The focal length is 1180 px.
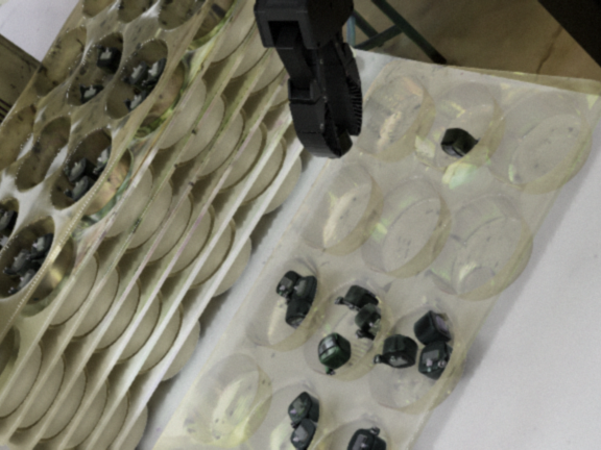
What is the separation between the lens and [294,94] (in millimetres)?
1051

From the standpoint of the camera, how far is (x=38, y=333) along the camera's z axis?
1271 millimetres

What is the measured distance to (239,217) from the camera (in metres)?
1.40

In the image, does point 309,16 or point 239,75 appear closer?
point 309,16

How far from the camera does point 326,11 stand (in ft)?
3.35

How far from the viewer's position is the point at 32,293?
125.4 cm

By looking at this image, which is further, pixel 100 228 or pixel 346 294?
pixel 100 228

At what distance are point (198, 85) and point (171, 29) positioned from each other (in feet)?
0.23

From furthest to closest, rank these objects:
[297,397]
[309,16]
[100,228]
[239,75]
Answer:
[239,75] → [100,228] → [297,397] → [309,16]

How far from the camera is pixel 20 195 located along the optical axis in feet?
4.60

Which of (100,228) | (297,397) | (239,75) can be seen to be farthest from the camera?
(239,75)

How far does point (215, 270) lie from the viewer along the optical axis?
1.45 metres

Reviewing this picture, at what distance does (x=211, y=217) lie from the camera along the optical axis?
4.733ft

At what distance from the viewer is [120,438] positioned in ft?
4.40

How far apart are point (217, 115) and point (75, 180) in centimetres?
17.6

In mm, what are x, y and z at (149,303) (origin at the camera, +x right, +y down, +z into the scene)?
(-169, 88, 1330)

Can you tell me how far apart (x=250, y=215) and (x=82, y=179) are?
19.9cm

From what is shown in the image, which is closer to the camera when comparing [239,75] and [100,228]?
[100,228]

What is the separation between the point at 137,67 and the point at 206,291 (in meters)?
0.27

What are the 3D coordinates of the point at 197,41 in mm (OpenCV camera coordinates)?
(-122, -218, 1405)

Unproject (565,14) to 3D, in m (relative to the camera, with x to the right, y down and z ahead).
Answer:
(0.363, -0.290, 1.612)

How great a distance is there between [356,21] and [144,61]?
5.600 feet

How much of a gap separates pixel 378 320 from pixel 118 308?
32.6cm
